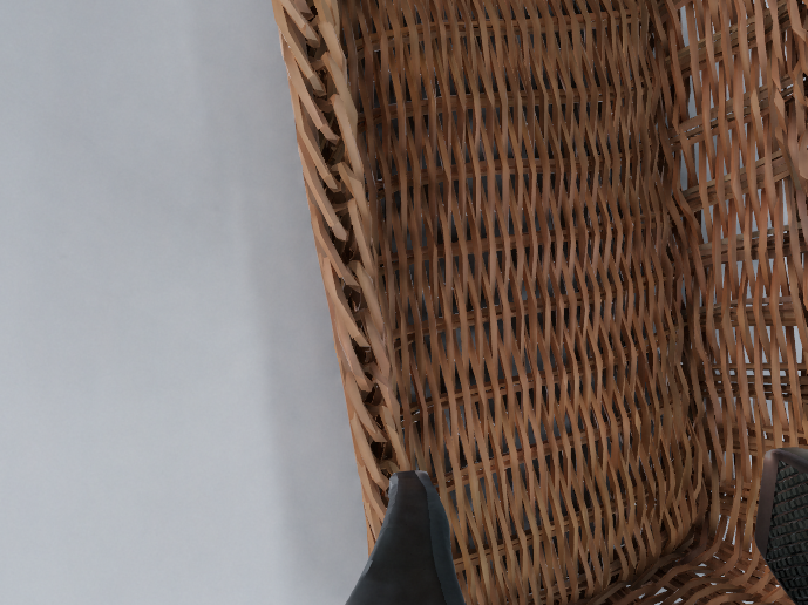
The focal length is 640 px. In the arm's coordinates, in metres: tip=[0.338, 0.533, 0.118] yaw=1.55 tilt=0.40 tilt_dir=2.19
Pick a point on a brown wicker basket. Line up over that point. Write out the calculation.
Brown wicker basket: pixel (360, 357)
Spot straight below the gripper: (391, 402)
Gap right in the picture ≈ -0.024 m
Gap up in the picture ≈ 0.022 m
Picture right, in the arm's axes = (cos(yaw), sin(yaw)) = (cos(1.55), sin(1.55)) = (0.021, 1.000)
Picture up, in the arm's axes = (-sin(yaw), cos(yaw)) = (-1.000, 0.021)
Move = gap right * picture right + gap up * picture up = -0.024 * (0.021, 1.000) + 0.022 * (-1.000, 0.021) = (-0.023, -0.024) m
Target = tip + move = (0.338, 0.533) + (-0.023, -0.024) = (0.315, 0.509) m
Length of the move = sqrt((-0.023)^2 + (-0.024)^2) = 0.033 m
Lined up before the move (within 0.02 m)? 0.033 >= 0.02, so no
